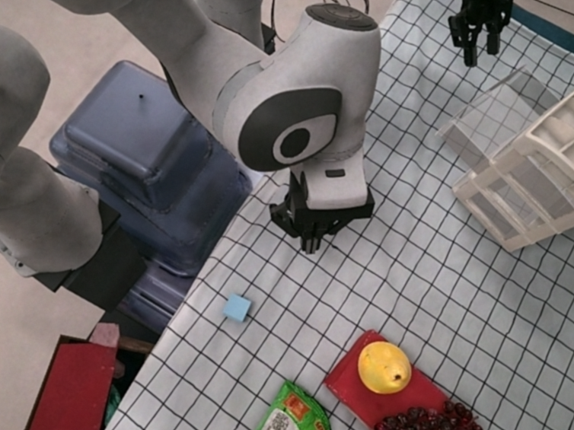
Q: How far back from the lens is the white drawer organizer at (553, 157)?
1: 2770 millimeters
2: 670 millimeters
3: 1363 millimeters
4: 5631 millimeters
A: 2: 670 millimeters
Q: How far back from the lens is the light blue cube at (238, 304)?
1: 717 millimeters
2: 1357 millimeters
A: 1: 717 millimeters
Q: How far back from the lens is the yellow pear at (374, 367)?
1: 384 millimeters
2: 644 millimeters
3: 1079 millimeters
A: 2: 644 millimeters
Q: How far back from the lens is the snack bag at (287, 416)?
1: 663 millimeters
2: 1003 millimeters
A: 1: 663 millimeters
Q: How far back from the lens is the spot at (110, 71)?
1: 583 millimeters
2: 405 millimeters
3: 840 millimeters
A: 3: 840 millimeters
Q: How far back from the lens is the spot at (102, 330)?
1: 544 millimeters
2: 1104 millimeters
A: 2: 1104 millimeters
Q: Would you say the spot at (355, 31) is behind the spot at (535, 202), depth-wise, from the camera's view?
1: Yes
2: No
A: 2: No
